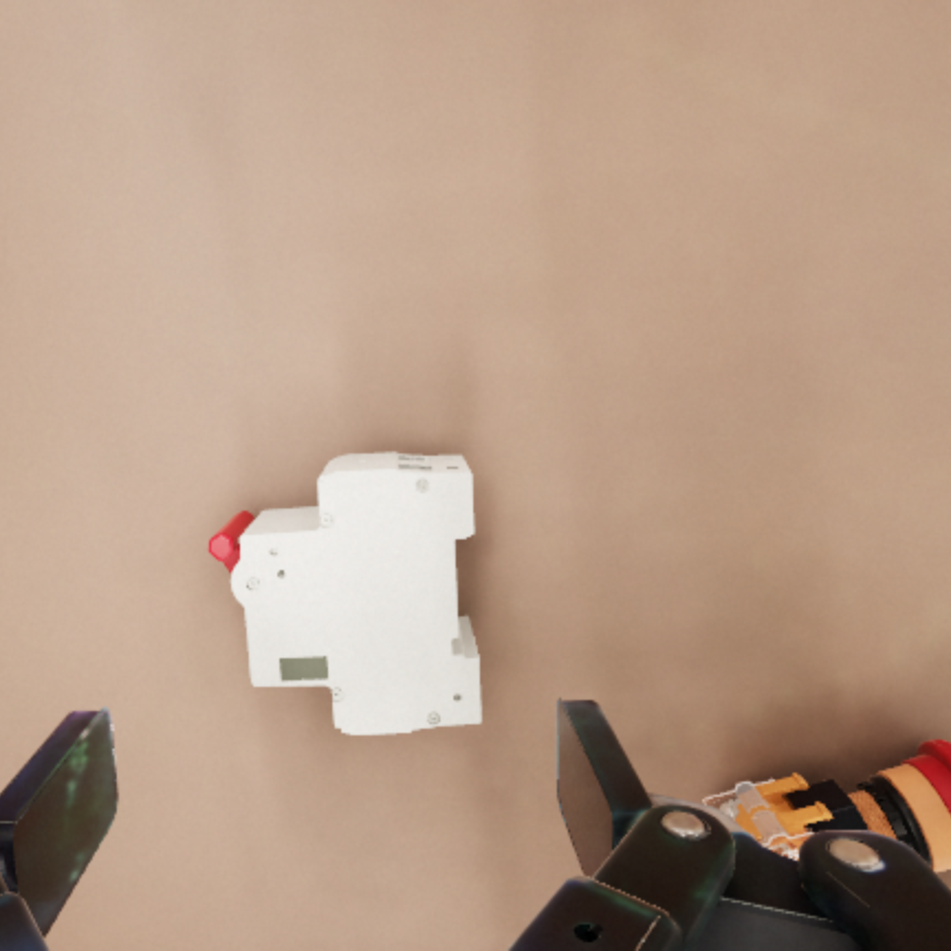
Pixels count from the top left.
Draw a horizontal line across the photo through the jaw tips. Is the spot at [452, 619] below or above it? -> above
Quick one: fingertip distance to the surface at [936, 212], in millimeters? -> 226
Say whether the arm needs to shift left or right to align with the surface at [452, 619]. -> right
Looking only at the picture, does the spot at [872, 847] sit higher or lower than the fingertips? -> lower
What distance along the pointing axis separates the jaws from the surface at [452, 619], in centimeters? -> 5.8
